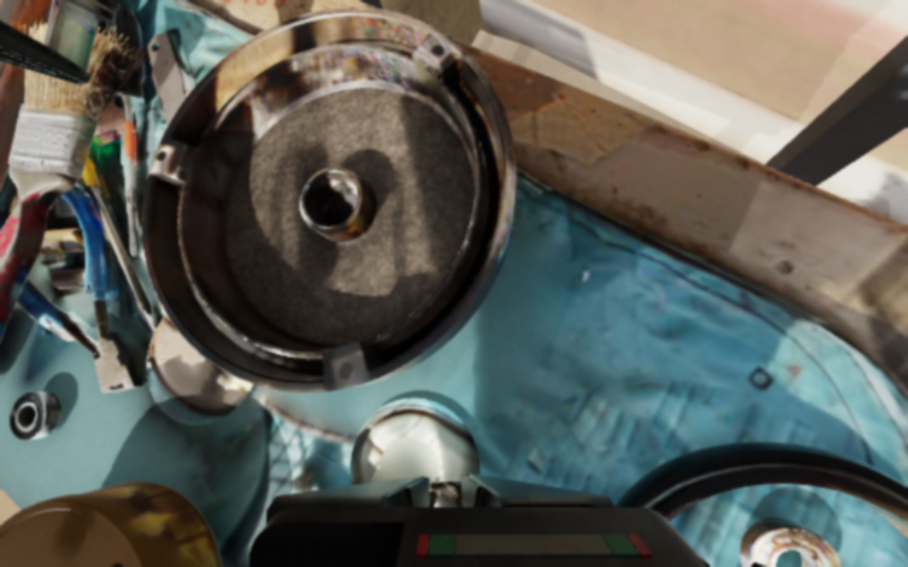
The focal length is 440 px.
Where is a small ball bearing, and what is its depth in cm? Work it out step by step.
Location: (24, 423)
Endpoints: (10, 416), (61, 416)
Size in the image = 61 - 10 = 51 px
Physical size: about 3.0 cm
Depth = focal length * physical size / size in the image = 440 * 3.0 / 51 = 25.9 cm
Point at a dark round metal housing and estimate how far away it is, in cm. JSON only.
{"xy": [359, 160], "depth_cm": 24.1}
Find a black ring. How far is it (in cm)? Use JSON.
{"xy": [677, 491], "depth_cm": 18.1}
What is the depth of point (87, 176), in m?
0.282
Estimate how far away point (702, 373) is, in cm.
20.5
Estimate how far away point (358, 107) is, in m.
0.246
